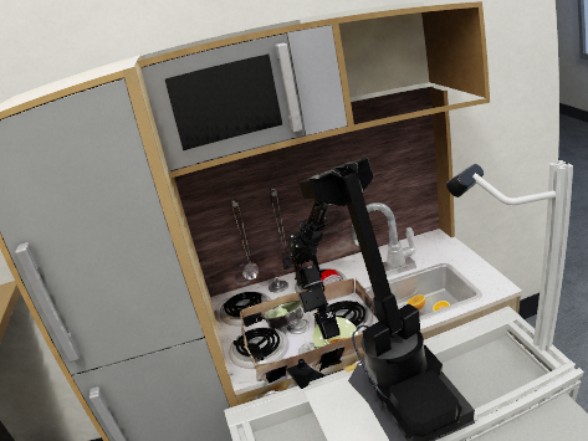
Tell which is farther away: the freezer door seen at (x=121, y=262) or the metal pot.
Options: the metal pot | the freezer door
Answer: the metal pot
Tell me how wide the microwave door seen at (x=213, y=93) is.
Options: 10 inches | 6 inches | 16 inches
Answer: 10 inches
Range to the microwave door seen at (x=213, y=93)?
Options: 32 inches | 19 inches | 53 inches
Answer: 32 inches
